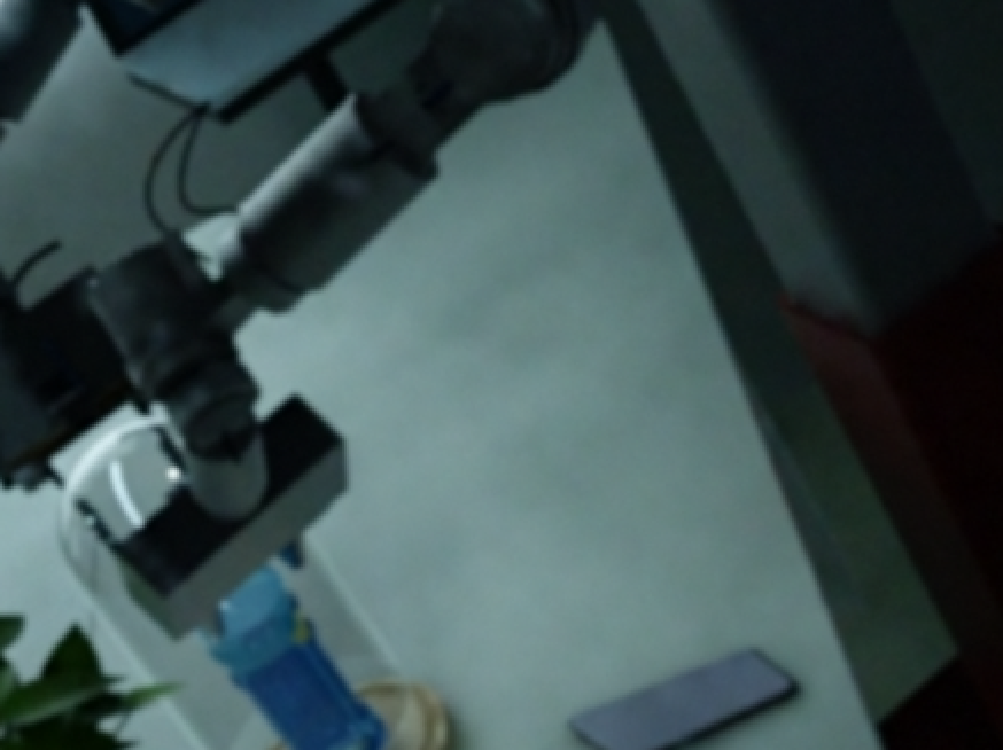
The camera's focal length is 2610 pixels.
Query: How far does the phone extend at its longest?
A) 0.14 m
B) 0.24 m
Result: A) 0.14 m
Query: please estimate depth for the phone
A) 0.52 m
B) 0.96 m
C) 1.76 m
D) 3.23 m
Result: C) 1.76 m
